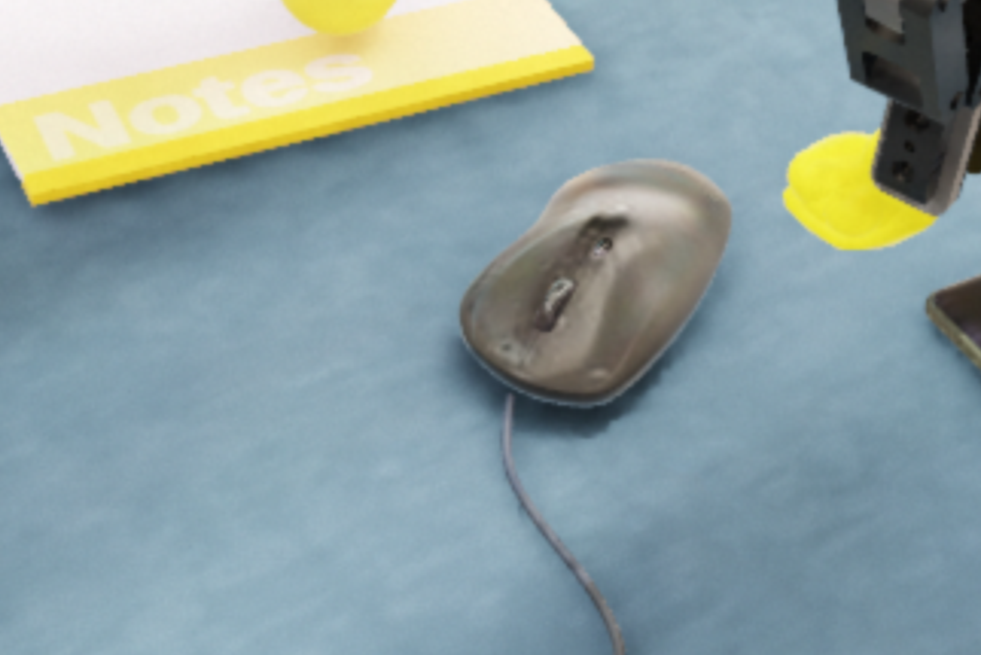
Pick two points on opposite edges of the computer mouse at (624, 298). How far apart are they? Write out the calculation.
Actual span ≈ 5.5 cm
Edges: (539, 218), (672, 343)
Apparent span = √((672 - 539)² + (343 - 218)²) = 183 px
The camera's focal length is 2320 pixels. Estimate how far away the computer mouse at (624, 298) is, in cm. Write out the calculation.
Depth = focal length × actual span / apparent span = 2320 × 5.5 / 183 = 69.7 cm
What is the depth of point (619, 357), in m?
0.677
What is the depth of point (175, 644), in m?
0.615
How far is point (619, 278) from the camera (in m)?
0.686
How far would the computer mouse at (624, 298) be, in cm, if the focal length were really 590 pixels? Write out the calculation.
Depth = focal length × actual span / apparent span = 590 × 5.5 / 183 = 17.7 cm
